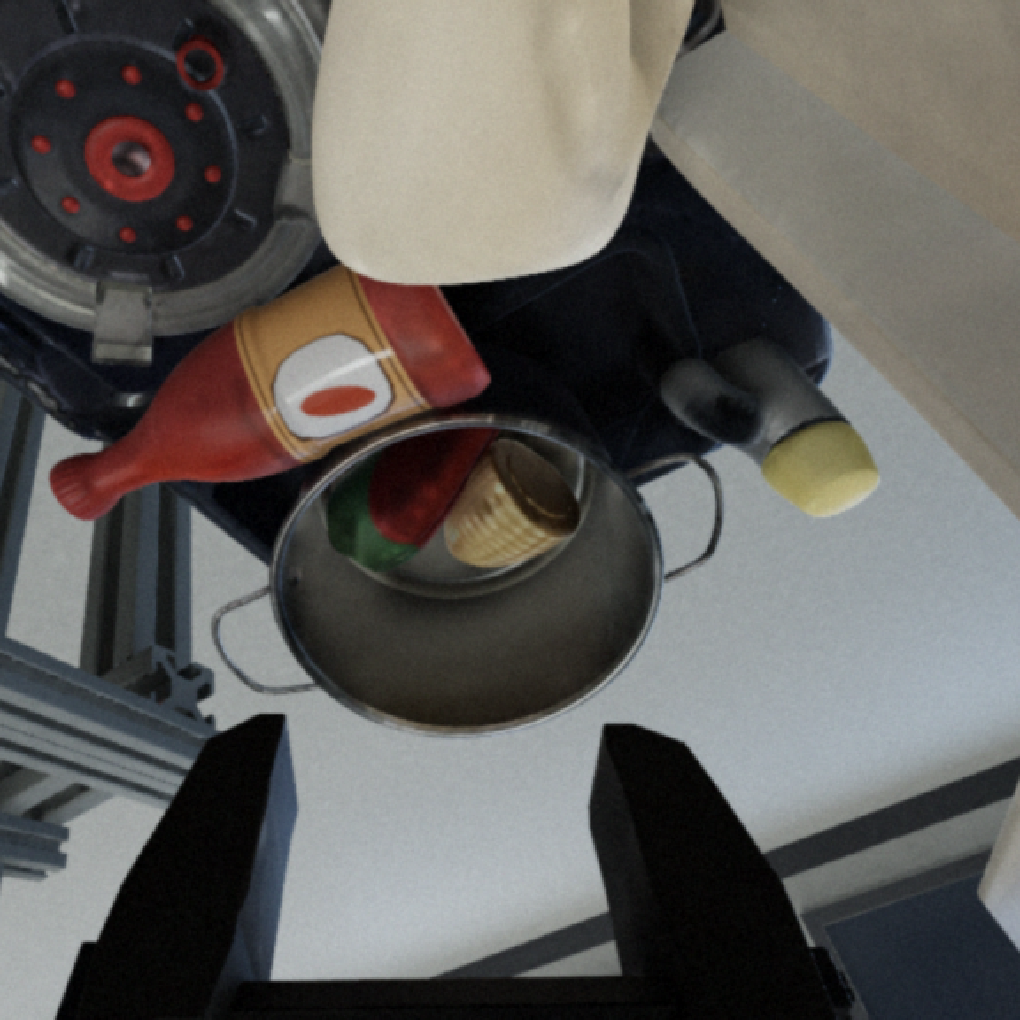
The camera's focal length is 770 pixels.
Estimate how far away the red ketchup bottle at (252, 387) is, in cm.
16.5
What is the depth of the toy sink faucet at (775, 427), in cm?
21.3
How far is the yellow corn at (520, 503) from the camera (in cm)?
23.4
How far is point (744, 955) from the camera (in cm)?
9.2
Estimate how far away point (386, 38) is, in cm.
10.8
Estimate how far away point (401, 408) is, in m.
0.164
